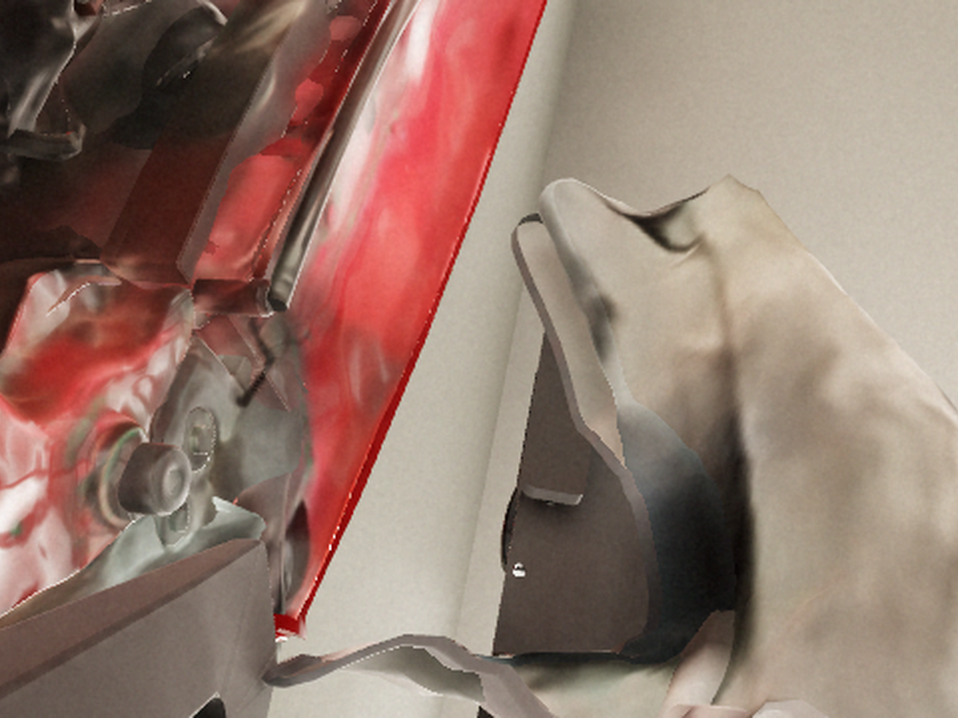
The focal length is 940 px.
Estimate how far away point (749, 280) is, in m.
0.102
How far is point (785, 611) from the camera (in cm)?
8.1
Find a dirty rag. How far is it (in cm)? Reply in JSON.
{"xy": [799, 495], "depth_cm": 8.5}
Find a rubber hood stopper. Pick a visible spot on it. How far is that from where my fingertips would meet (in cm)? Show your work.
Where the fingertips would meet: at (610, 600), depth ≈ 8.7 cm
Rubber hood stopper: at (170, 471), depth ≈ 27.3 cm
Forward = object depth - fingertip depth = 27.3 - 8.7 = 18.6 cm
Right of the fingertips ≈ -11.0 cm
Down from the fingertips ≈ 1.0 cm
Straight-line distance = √(forward² + right² + down²) = √(18.6² + (-11.0)² + 1.0²) = 21.6 cm
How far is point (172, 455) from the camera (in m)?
0.271
